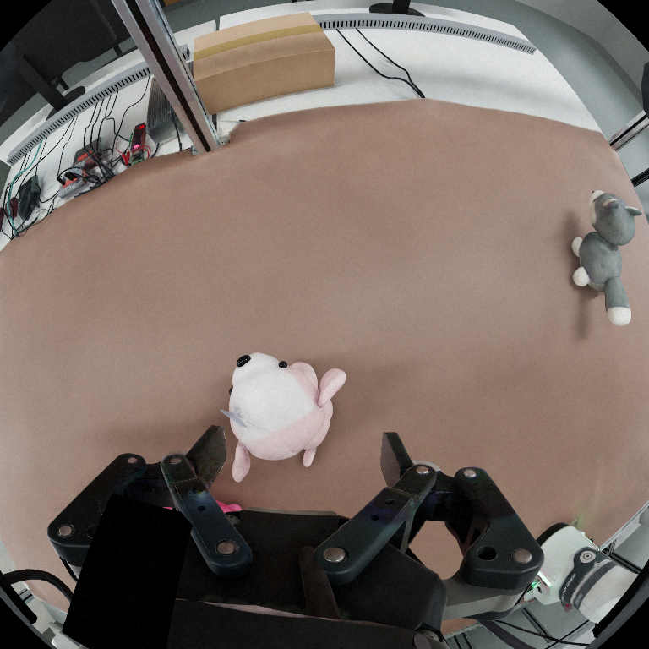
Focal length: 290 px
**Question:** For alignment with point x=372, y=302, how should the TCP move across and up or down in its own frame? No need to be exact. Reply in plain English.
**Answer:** The alignment correction needed for point x=372, y=302 in the gripper's own frame is 8 cm to the right and 8 cm up.

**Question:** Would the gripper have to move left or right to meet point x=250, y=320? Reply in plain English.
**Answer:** Aligning the TCP with point x=250, y=320 requires a shift to the left.

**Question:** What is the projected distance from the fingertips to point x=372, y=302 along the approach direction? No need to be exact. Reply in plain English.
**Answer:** The remaining forward travel before the fingers are even with point x=372, y=302 is 29 cm.

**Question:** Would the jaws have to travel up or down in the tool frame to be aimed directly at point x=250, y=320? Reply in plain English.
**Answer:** To aim directly at point x=250, y=320, the end effector must shift, in its own frame, up.

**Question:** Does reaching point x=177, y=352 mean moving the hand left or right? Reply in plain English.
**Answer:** To reach point x=177, y=352, the hand has to go left.

